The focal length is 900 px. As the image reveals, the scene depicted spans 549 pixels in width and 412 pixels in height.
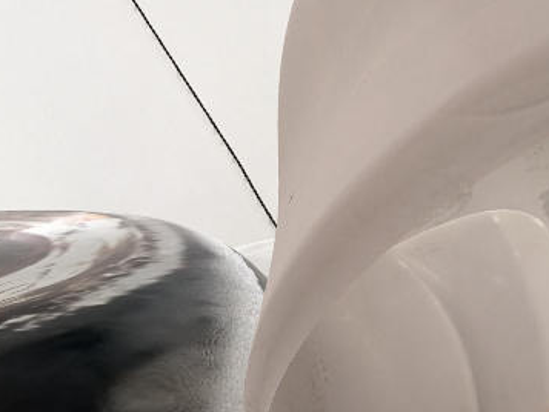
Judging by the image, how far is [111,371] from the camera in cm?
26.1

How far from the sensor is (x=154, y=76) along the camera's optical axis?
78.0 centimetres

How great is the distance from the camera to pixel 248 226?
731 millimetres

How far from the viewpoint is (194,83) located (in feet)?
2.598

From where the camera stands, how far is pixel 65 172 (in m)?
0.697

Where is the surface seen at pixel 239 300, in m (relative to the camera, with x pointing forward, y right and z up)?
(0.318, -0.012, -0.033)

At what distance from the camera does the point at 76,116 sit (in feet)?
2.390

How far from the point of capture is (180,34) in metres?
0.817

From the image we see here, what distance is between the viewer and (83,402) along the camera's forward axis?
0.251 metres

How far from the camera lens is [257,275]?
1.162 feet

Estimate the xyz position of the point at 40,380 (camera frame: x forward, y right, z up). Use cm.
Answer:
(25.2, -6.4, -4.8)

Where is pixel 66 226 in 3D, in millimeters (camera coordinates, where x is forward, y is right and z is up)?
(383, -86, -8)
